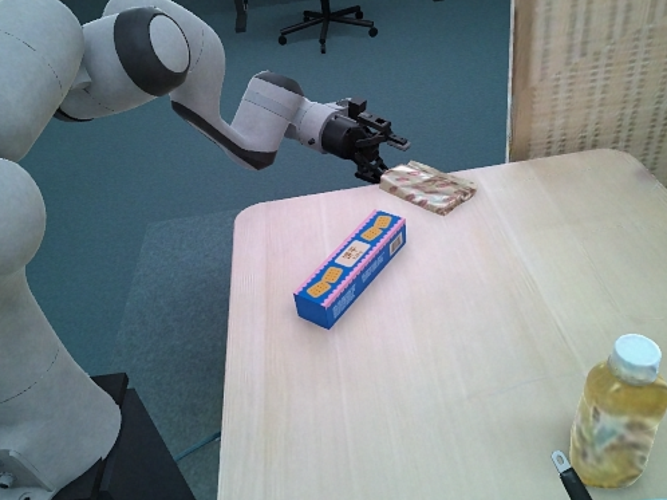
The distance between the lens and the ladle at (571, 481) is 472 mm.
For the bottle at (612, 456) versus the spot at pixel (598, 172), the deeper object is the spot at pixel (598, 172).
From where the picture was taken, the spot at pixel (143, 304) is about 2010 mm away.
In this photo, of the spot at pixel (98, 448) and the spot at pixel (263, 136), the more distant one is the spot at pixel (263, 136).
